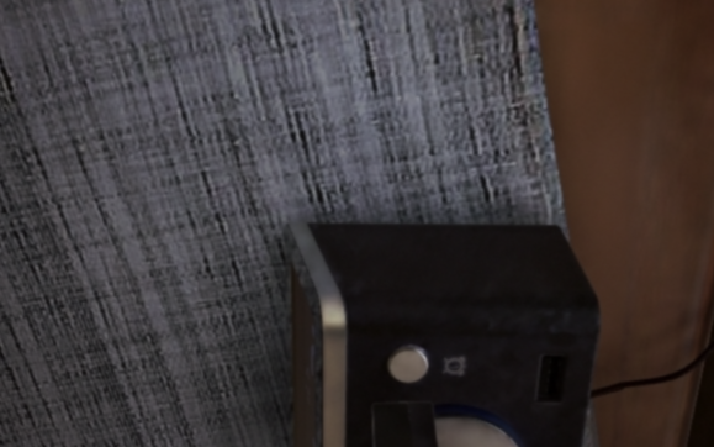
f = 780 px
Could you estimate how far point column 10, row 350 is from the camera?

271 mm

Estimate depth: point column 201, row 267.

257 mm

I'm checking: point column 360, row 11 further than 120 mm from the camera?

yes

depth from camera for point column 488, row 196

245 mm

What distance separates point column 662, row 122 from the camera?

240 mm

How far back from the lens is point column 564, row 201?

249 mm

What depth does the camera see point column 625, row 169 at?

245 mm

